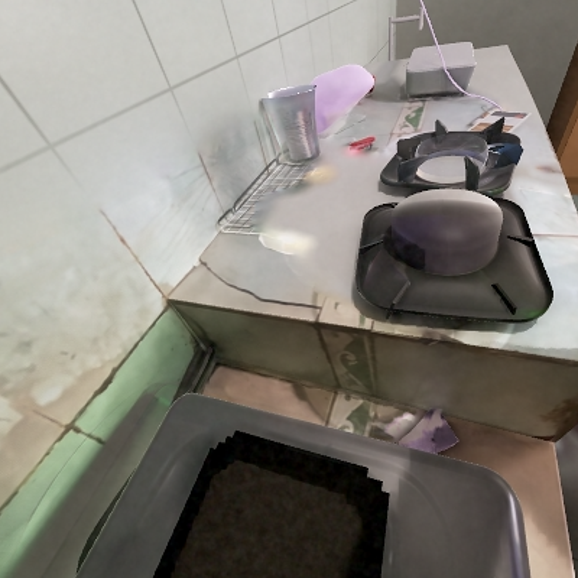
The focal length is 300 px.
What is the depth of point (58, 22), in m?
0.309
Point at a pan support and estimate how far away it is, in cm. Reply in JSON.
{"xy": [496, 275], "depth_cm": 34.9}
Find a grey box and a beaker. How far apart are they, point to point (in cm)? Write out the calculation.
Grey box: pixel (421, 80), depth ≈ 86.9 cm
Beaker: pixel (285, 110), depth ≈ 66.1 cm
Difference across the image ≈ 42.2 cm
Depth difference = 86.9 − 66.1 = 20.8 cm
Straight-line distance = √(difference across the image² + depth difference²) = √(42.2² + 20.8²) = 47.0 cm
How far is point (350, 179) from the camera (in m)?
0.639
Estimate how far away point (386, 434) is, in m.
0.472
